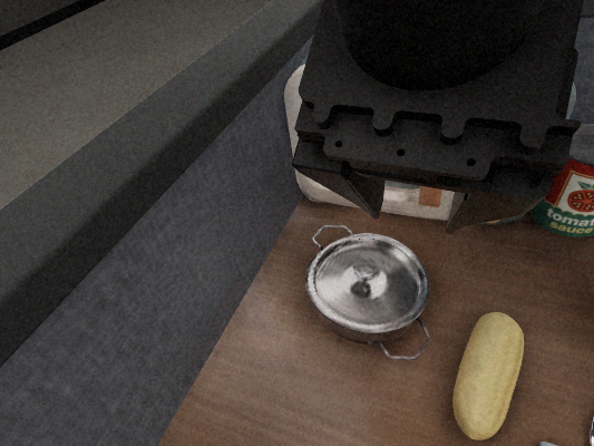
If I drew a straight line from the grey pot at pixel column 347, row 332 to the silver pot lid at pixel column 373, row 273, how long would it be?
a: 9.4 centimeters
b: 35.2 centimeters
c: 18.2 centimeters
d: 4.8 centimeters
d: 4.8 centimeters

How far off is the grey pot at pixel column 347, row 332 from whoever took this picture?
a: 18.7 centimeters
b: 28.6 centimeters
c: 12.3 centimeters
b: 28.6 centimeters

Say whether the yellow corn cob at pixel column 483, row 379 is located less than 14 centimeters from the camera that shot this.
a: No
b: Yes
a: No

